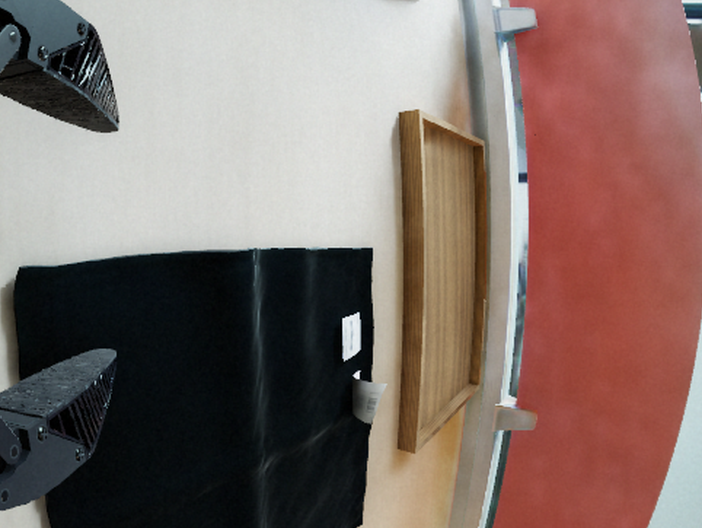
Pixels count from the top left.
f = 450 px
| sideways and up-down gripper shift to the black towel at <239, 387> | 4 cm to the right, 10 cm down. |
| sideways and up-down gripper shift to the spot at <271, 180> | 5 cm to the right, 4 cm up. |
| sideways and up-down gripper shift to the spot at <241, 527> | 3 cm to the right, 21 cm down. |
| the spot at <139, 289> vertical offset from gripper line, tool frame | 3 cm down. |
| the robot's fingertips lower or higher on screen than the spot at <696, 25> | Lower. |
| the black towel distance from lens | 29 cm. |
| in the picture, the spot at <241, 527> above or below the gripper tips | Below. |
